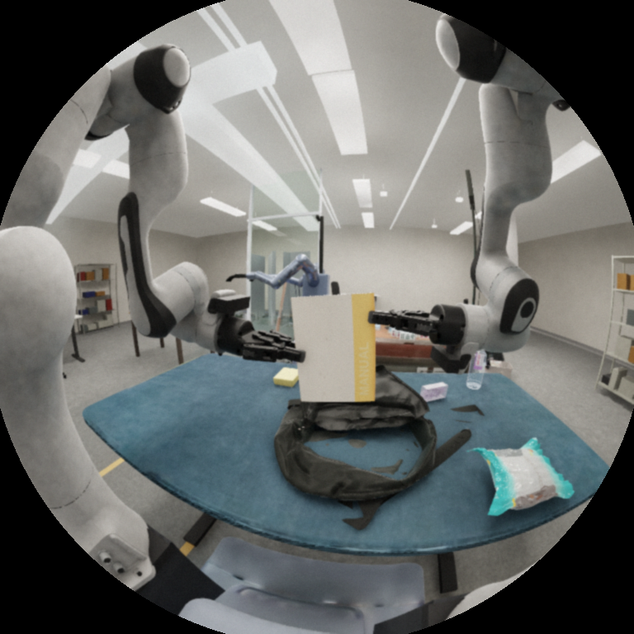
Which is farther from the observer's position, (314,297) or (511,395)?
(511,395)

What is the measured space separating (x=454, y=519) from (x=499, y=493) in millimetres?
85

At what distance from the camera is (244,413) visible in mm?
553

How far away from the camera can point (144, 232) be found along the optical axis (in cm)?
26.1

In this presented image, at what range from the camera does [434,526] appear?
208 mm

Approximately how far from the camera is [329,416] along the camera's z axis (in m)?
0.503

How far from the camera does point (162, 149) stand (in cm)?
22.5

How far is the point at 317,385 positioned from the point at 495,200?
1.528 ft

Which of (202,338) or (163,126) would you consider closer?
(163,126)

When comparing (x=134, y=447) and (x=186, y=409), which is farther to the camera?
(x=186, y=409)

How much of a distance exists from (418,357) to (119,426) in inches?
57.23

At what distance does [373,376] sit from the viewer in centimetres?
40.5

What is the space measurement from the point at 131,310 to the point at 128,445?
0.326 metres

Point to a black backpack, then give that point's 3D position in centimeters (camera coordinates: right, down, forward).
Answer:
[361,485], at (7.5, 28.1, 30.1)

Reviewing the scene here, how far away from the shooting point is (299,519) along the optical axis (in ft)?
0.822

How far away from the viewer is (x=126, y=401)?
49.8 cm

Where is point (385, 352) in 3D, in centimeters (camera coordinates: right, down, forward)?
(42.1, 21.9, 133.3)

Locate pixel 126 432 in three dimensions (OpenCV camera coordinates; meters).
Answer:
(-0.470, 0.286, 0.369)
